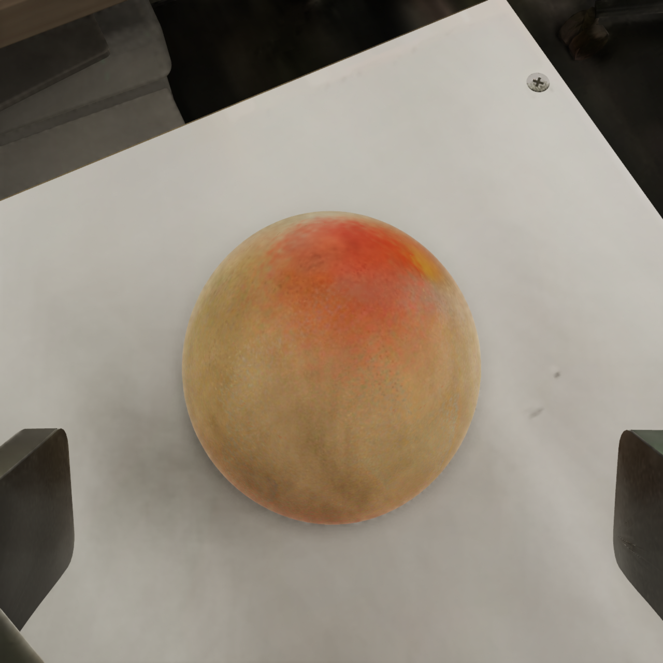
Operator: Compute the x-y correction (tool frame, no approach) needed to point the gripper at the spot at pixel (x=517, y=157). In centimeters, please. No need to be exact. Number only. Use signs: + is left and down.
Robot: [-6, -6]
Operator: lateral/vertical alignment correction for the spot at pixel (x=47, y=333)
In centimeters, please. No need to be exact. Number only. Positive means left and down.
Robot: [+9, +0]
Operator: Need to align with the spot at pixel (x=398, y=73): what's my horizontal and vertical correction? In centimeters, please. No need to be exact. Number only. Count left and down as positive.
Robot: [-2, -8]
